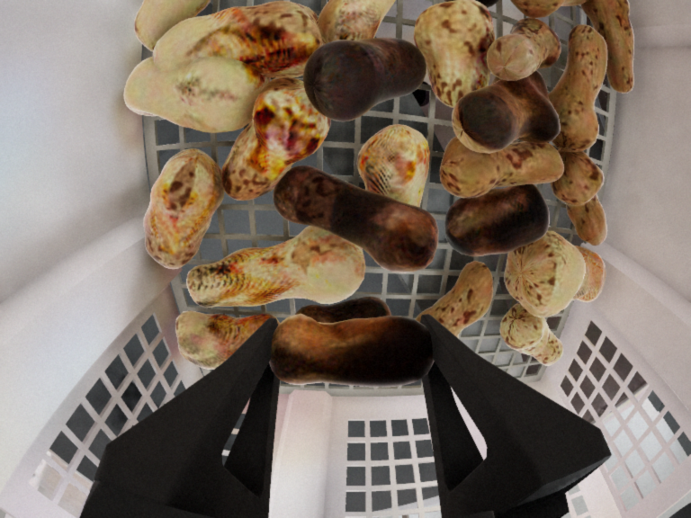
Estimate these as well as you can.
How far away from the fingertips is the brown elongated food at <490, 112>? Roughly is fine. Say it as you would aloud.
Four inches

